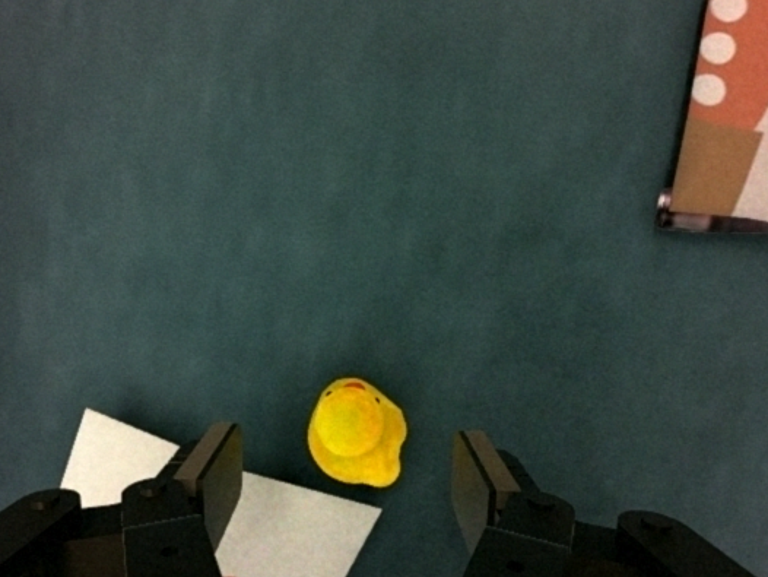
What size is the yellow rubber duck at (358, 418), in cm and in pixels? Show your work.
True size ~ 3.6 cm
Edge pixels: (348, 481), (365, 382)
Apparent size = sqrt((365 - 348)**2 + (481 - 382)**2) = 100 px
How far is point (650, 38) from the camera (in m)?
0.18
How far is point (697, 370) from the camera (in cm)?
20.2
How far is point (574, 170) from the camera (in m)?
0.19
